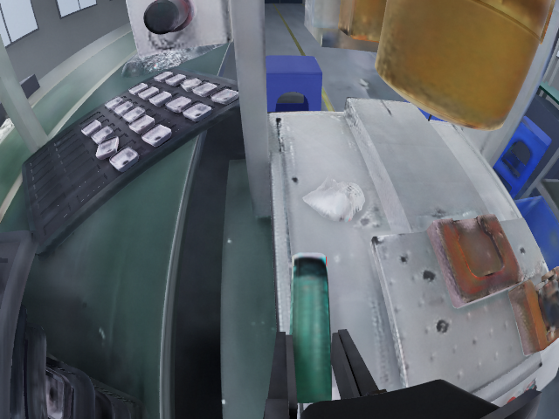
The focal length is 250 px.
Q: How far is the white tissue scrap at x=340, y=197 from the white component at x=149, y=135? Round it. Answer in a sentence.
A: They're about 29 centimetres apart.
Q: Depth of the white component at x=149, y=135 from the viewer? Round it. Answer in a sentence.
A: I'd estimate 33 centimetres.
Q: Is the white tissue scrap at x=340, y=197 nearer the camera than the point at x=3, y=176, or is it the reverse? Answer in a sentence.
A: The white tissue scrap at x=340, y=197 is nearer the lens.
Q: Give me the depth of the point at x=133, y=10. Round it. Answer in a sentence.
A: The camera is 13 centimetres from the point at x=133, y=10.
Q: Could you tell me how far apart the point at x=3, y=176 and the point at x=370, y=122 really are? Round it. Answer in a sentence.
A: It comes to 76 centimetres.
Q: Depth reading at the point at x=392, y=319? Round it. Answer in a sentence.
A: It's 14 centimetres away.
